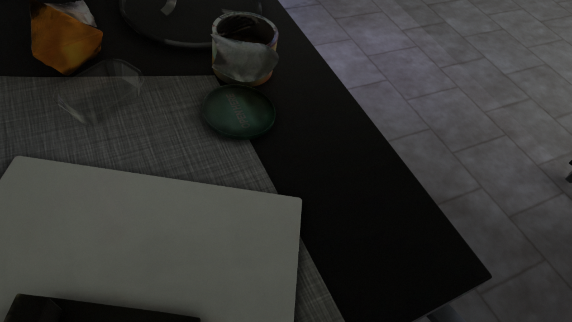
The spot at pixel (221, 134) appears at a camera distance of 18 inches.
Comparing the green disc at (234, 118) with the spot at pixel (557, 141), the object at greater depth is the spot at pixel (557, 141).
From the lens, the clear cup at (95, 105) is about 18 inches away.
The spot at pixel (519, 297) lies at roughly 48 inches from the camera.
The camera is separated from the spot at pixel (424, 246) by 16 inches.
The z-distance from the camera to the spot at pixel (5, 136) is 17 inches.
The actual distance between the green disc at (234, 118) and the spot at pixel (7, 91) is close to 10 inches.
